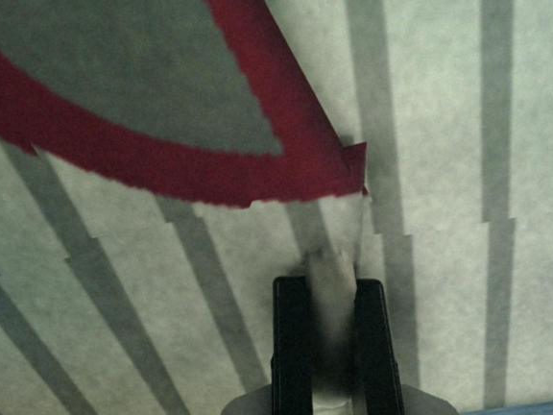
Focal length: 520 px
(1) Estimate the distance from the camera to the spot at (147, 206). [cm] Return JSON.
Solution: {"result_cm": 11.7}
(2) Need the farther of the spot at (337, 384) and the spot at (489, 400) from the camera. Return JSON.
Solution: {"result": "spot at (489, 400)"}
(3) What's the z-distance of the spot at (19, 247) from the camera? [cm] Return JSON.
Solution: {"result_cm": 12.3}
(4) Need the closer of the spot at (438, 192) and the spot at (57, 49) to the camera. Return JSON.
Solution: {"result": "spot at (57, 49)"}
